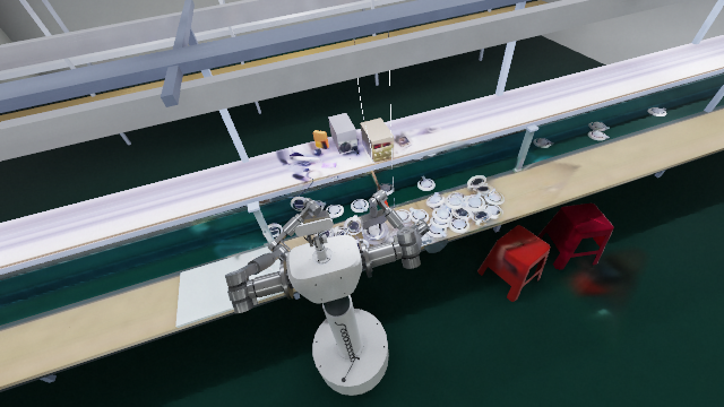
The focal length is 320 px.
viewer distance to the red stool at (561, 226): 2.61 meters
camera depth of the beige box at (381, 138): 1.91 meters
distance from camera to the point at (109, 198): 2.00 meters
